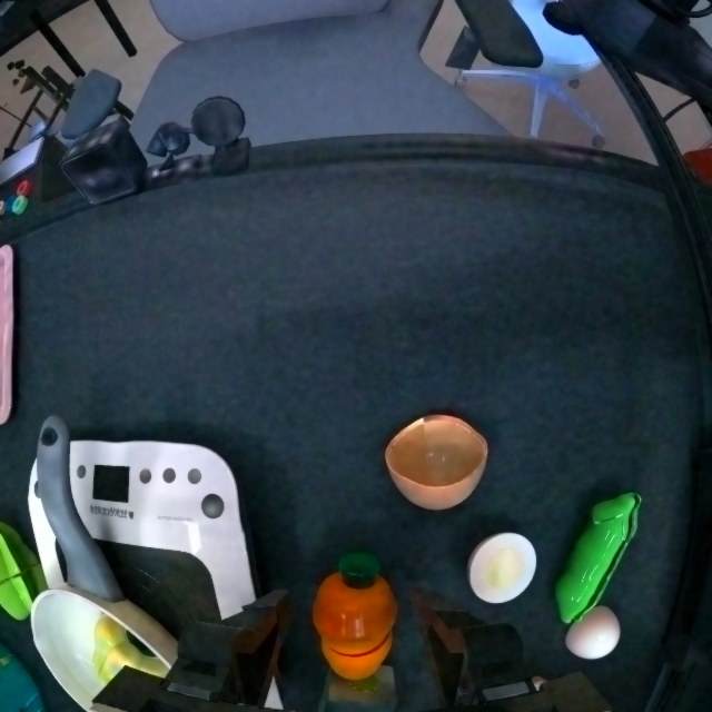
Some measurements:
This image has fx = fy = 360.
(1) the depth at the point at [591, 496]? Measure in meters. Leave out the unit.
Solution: 0.177
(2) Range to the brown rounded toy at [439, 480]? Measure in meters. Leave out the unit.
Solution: 0.177
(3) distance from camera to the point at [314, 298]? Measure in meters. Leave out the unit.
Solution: 0.193
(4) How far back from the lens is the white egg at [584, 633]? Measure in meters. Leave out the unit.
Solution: 0.151
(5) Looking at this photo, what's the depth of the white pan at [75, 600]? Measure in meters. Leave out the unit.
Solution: 0.131
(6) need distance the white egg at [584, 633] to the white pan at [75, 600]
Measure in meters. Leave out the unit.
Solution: 0.314
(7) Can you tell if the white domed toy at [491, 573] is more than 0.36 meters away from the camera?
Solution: Nope.
